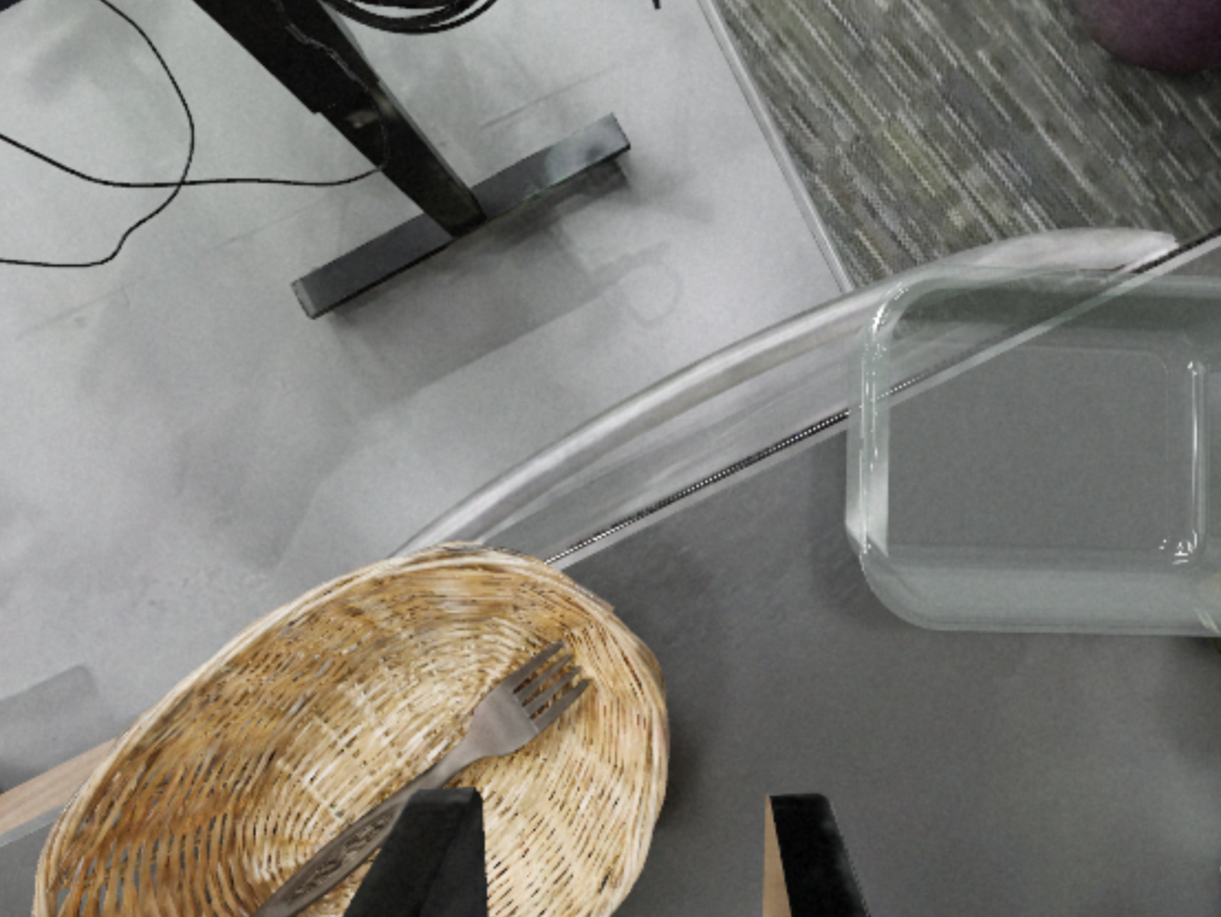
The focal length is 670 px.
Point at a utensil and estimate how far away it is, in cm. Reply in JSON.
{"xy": [347, 854], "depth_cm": 26.1}
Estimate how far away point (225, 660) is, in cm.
22.4
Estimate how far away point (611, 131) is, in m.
1.111
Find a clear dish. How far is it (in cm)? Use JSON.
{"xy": [964, 444], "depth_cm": 29.3}
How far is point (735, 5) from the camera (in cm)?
119.4
